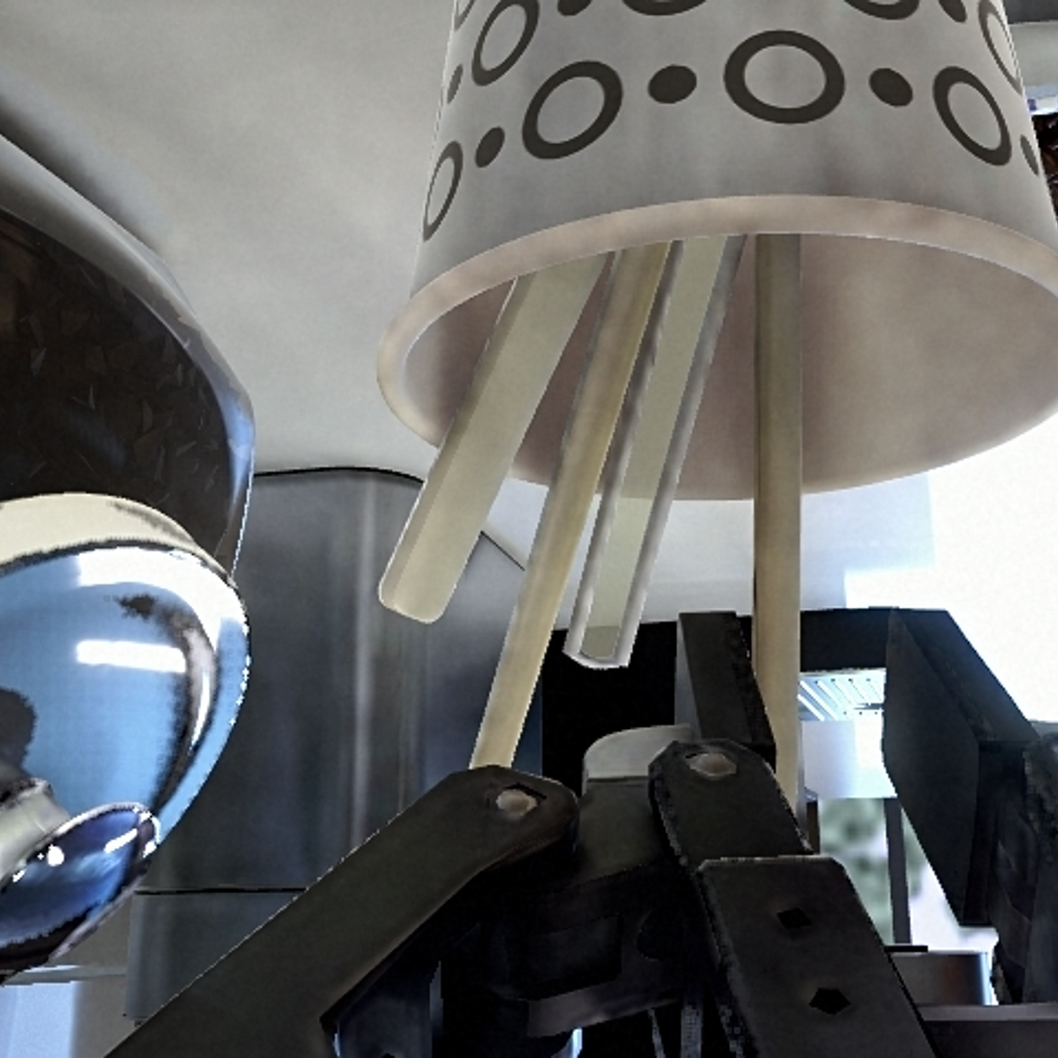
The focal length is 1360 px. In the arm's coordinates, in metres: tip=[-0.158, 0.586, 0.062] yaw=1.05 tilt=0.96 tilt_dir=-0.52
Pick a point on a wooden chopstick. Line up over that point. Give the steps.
Wooden chopstick: at (781, 521)
Going straight down, the gripper lands at: (773, 145)
Error right in the image ≈ 0.003 m
Error up in the image ≈ -0.028 m
Image right, in the arm's axes = (cos(yaw), sin(yaw)) = (cos(1.05), sin(1.05)) = (0.498, 0.867)
Image up, in the arm's axes = (-sin(yaw), cos(yaw)) = (-0.867, 0.498)
Move = error right × image right + error up × image up = 0.003 × (0.498, 0.867) + (-0.028) × (-0.867, 0.498) = (0.026, -0.011) m
Target = tip + move = (-0.158, 0.586) + (0.026, -0.011) = (-0.132, 0.575) m
Distance to move = √(0.026² + (-0.011)²) = 0.028 m
Lined up before moving (within 0.02 m)? 0.028 ≥ 0.02, so no
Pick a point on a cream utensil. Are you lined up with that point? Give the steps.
Cream utensil: at (631, 481)
Going straight down, the gripper lands at: (773, 145)
Error right in the image ≈ -0.020 m
Error up in the image ≈ -0.028 m
Image right, in the arm's axes = (cos(yaw), sin(yaw)) = (cos(1.05), sin(1.05)) = (0.498, 0.867)
Image up, in the arm's axes = (-sin(yaw), cos(yaw)) = (-0.867, 0.498)
Move = error right × image right + error up × image up = -0.020 × (0.498, 0.867) + (-0.028) × (-0.867, 0.498) = (0.014, -0.031) m
Target = tip + move = (-0.158, 0.586) + (0.014, -0.031) = (-0.144, 0.555) m
Distance to move = √(0.014² + (-0.031)²) = 0.034 m
Lined up (within 0.02 m)? 0.034 ≥ 0.02, so no
